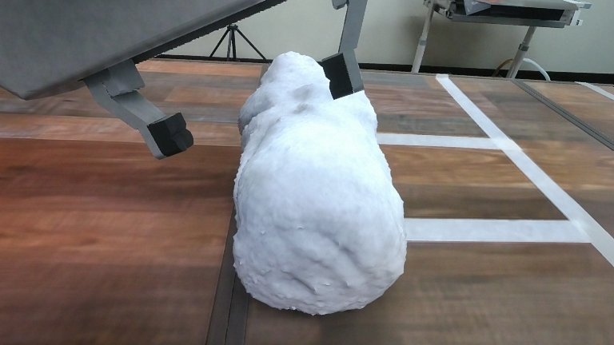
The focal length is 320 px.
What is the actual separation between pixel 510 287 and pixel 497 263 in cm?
2.1

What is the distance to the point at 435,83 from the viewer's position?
1.825 ft

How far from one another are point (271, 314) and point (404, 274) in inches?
3.90

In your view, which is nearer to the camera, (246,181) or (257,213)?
(257,213)

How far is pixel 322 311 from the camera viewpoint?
18.4 centimetres

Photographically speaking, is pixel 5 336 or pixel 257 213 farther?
pixel 5 336

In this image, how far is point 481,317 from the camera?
8.22 inches

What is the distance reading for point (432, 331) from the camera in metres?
0.199

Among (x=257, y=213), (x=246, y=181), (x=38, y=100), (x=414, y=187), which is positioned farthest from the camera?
(x=38, y=100)

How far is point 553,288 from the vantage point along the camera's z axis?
0.231 metres

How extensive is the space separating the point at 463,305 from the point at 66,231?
0.292 m

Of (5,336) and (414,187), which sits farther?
(414,187)

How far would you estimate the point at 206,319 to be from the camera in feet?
0.641

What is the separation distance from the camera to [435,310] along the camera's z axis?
21.1 cm

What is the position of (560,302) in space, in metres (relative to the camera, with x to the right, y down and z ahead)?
(0.176, 0.090, 0.222)

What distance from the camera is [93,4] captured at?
0.123 metres

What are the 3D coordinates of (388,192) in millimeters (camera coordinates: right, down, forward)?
(47, 11, 184)

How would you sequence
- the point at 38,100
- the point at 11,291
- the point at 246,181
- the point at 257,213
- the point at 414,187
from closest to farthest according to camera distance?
the point at 257,213
the point at 246,181
the point at 11,291
the point at 414,187
the point at 38,100

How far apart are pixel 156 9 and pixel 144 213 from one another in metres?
0.187

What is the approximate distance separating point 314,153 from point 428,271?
0.445 feet

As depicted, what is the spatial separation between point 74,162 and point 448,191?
1.199ft

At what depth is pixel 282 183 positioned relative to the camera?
158 millimetres

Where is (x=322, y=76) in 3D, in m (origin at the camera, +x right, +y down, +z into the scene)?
(0.013, -0.083, 0.274)
